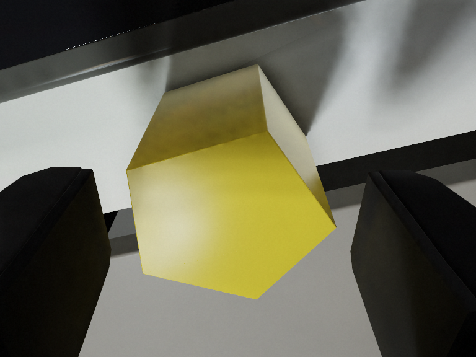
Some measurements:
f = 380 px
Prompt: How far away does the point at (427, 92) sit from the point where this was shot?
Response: 0.099 metres

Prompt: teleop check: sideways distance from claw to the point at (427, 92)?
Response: right by 0.050 metres

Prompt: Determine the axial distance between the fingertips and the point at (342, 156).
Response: 0.032 metres

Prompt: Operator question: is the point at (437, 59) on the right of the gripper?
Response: yes

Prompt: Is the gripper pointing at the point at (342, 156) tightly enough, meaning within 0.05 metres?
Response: yes

